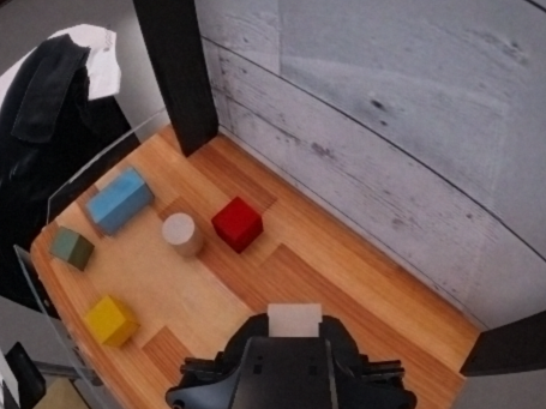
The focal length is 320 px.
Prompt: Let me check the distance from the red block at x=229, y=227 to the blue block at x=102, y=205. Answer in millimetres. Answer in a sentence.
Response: The vector from the red block at x=229, y=227 to the blue block at x=102, y=205 has a length of 124 mm.

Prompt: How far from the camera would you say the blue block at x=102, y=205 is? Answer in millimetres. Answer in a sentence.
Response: The range from the camera to the blue block at x=102, y=205 is 269 mm.

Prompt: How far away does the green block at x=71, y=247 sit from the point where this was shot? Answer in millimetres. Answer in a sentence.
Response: Along the camera's viewing axis, the green block at x=71, y=247 is 249 mm out.

